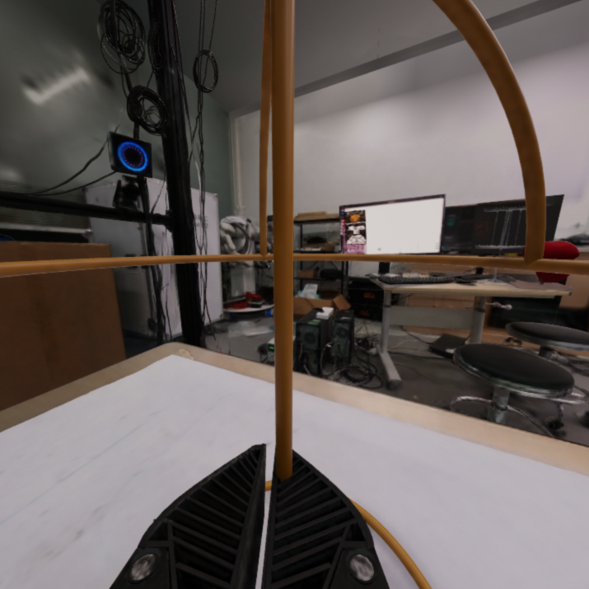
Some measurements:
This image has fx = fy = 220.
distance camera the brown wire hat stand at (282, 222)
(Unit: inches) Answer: 2.1 inches
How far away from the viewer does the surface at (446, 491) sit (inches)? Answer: 7.1 inches
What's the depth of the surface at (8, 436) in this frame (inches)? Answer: 8.9 inches
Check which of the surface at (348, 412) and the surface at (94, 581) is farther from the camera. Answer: The surface at (348, 412)
